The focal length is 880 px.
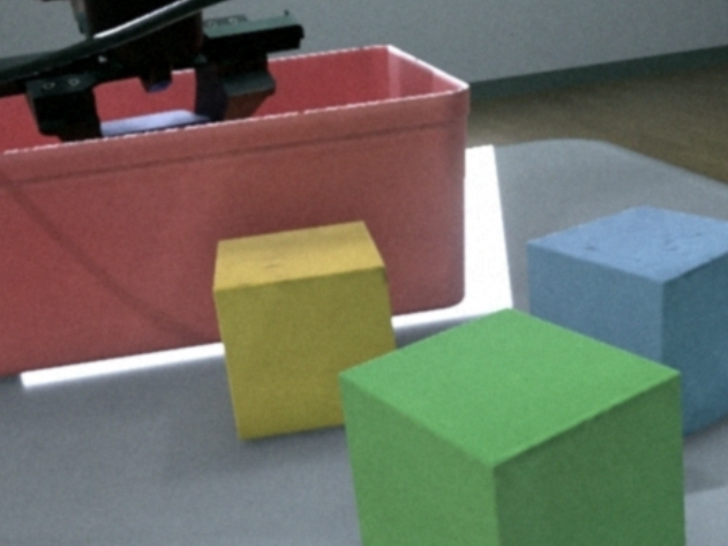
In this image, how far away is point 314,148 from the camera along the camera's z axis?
0.37m

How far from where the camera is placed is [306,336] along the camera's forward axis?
30.9 centimetres

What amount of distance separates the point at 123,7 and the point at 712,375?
29.4cm

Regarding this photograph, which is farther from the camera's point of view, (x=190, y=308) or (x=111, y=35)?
(x=190, y=308)

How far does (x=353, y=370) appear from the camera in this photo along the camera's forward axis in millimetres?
229

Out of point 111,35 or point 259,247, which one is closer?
point 111,35

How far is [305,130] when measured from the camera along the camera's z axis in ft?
1.21

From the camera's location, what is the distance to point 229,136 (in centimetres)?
36.6

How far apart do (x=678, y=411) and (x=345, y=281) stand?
12.7 cm

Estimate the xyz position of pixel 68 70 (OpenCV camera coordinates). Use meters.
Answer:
(-0.147, -0.101, 0.434)

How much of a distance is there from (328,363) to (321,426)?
0.03m

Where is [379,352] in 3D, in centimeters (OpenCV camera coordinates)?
(0.5, 2.8, 31.5)

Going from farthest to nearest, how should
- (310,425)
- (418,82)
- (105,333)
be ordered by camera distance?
(418,82), (105,333), (310,425)

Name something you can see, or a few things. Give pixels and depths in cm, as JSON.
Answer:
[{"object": "yellow block", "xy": [312, 313], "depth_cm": 30.6}, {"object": "green block", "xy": [487, 456], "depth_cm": 18.3}]

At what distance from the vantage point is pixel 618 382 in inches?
8.15

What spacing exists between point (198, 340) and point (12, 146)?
283 mm

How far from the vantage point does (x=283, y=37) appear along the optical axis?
18.83 inches

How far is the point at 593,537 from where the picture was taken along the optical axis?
20.4 centimetres
